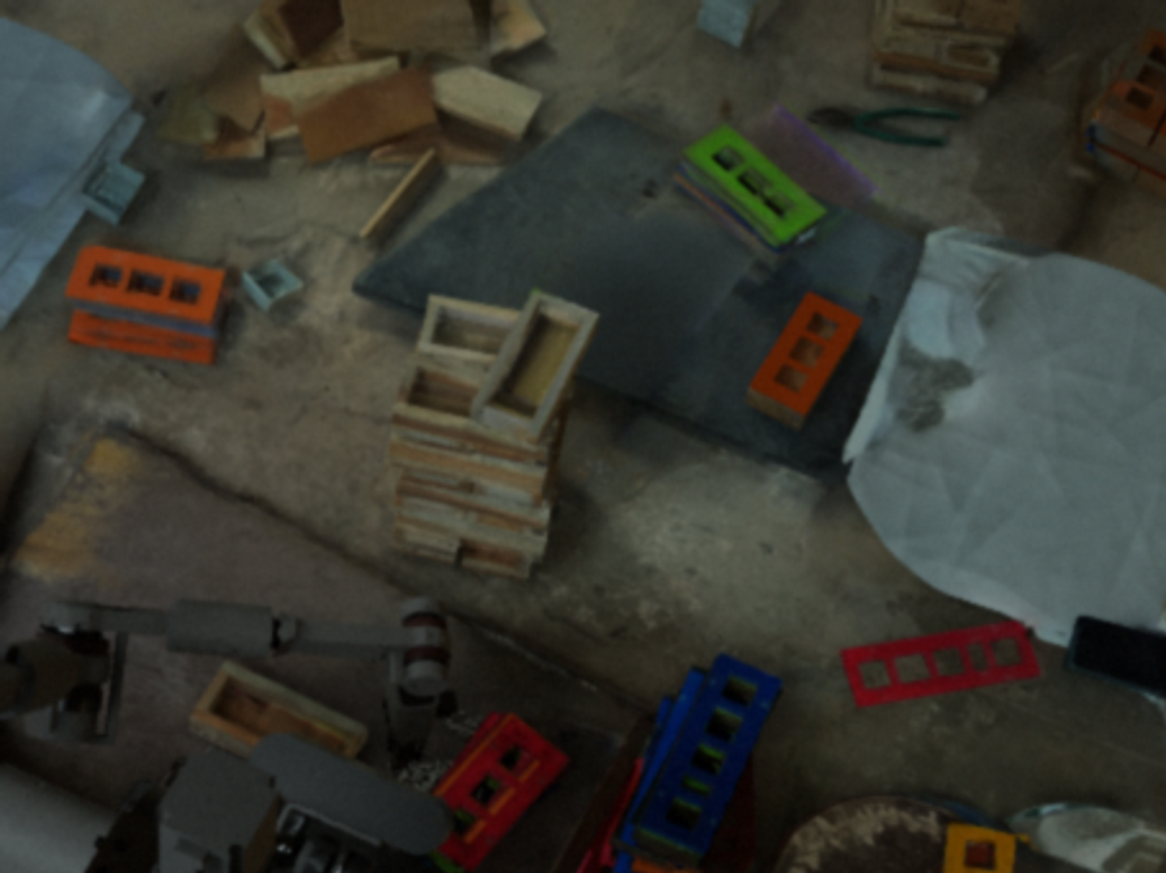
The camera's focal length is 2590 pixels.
- the open wooden box seen at (535, 363) - width: 0.09 m
- the red frame panel seen at (900, 645) depth (from camera): 3.24 m
- the green face plate seen at (753, 204) distance from viewpoint: 3.46 m
